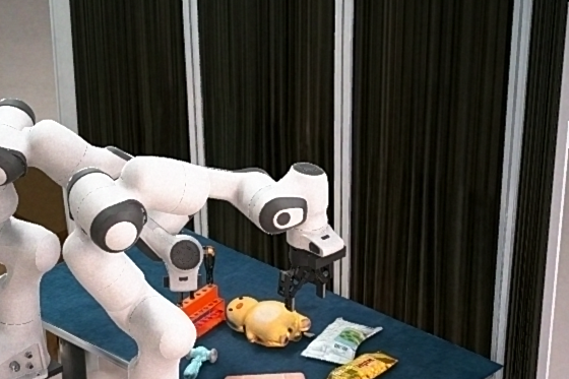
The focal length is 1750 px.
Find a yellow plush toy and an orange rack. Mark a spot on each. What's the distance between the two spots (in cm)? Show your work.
Yellow plush toy: pixel (274, 329), depth ≈ 426.9 cm
Orange rack: pixel (200, 306), depth ≈ 436.7 cm
Difference across the image ≈ 19.3 cm
Depth difference = 436.7 - 426.9 = 9.8 cm
Total distance = sqrt(difference across the image^2 + depth difference^2) = sqrt(19.3^2 + 9.8^2) = 21.6 cm
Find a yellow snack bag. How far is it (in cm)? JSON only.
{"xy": [364, 371], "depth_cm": 416.4}
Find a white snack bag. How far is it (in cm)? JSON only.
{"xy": [342, 334], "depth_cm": 430.5}
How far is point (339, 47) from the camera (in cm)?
435.8
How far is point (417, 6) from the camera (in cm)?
416.4
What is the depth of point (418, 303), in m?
4.546
